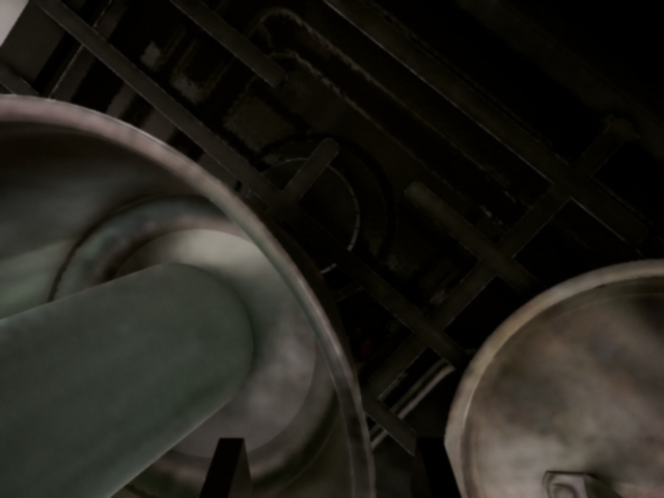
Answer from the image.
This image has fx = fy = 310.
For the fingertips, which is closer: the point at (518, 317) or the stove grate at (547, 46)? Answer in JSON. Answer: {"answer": "point at (518, 317)"}
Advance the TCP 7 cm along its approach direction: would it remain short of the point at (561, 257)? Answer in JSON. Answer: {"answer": true}
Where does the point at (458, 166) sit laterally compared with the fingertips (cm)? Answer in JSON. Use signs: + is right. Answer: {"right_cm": 8.3}
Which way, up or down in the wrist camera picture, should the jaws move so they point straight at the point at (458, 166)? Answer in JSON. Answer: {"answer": "up"}
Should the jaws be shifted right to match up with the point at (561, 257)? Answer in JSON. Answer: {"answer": true}
